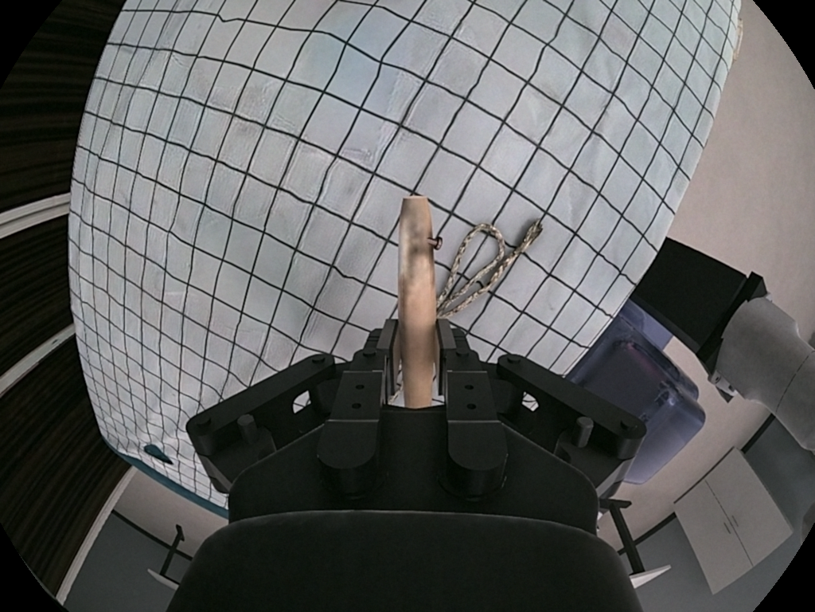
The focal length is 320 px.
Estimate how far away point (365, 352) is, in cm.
11.4
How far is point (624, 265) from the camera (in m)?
0.285
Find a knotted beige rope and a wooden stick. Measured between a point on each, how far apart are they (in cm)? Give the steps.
Knotted beige rope: at (533, 234), depth: about 27.0 cm
Wooden stick: at (419, 227), depth: about 12.6 cm
Offset across the image: about 11.5 cm
Depth offset = 27.0 - 12.6 = 14.4 cm
Total distance = sqrt(offset across the image^2 + depth offset^2) = sqrt(11.5^2 + 14.4^2) = 18.4 cm
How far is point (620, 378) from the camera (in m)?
0.455
